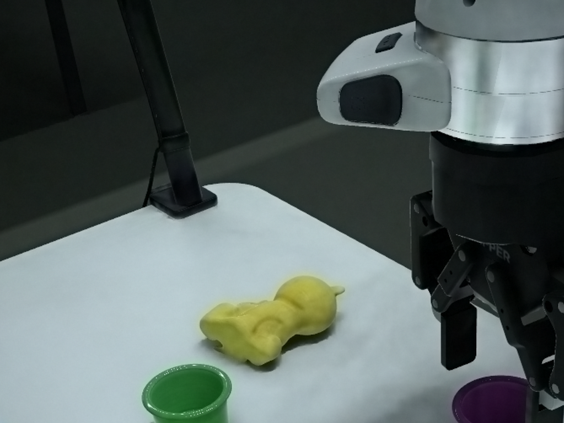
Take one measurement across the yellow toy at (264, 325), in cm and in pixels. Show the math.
Real span ≈ 8.7 cm
Edge pixels: (220, 341), (336, 300)
Span in the image = √((336 - 220)² + (341 - 300)²) = 123 px
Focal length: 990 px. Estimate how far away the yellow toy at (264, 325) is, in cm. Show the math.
Depth = focal length · real span / span in the image = 990 · 8.7 / 123 = 70.0 cm
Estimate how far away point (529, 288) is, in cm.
48.3
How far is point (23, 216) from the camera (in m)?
2.290
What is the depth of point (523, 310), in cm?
50.0
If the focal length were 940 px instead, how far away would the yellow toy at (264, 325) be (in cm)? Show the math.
Depth = focal length · real span / span in the image = 940 · 8.7 / 123 = 66.5 cm
